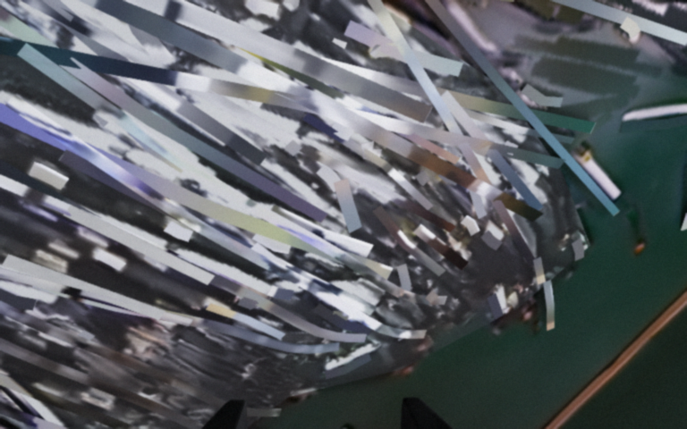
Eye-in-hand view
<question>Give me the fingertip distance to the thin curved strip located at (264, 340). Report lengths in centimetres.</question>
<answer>8.5</answer>
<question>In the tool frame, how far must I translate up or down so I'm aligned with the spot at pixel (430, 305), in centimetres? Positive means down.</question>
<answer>3.1</answer>
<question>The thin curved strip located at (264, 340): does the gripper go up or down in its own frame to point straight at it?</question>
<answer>down</answer>
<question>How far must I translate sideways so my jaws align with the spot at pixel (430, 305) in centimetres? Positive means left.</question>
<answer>-3.6</answer>
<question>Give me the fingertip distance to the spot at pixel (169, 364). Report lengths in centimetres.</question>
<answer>9.0</answer>
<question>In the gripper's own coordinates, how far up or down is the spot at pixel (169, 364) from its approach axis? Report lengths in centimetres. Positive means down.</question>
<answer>3.5</answer>
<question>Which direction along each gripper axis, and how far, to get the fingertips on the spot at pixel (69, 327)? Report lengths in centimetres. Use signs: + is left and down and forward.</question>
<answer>6.7, 1.7, 6.1</answer>
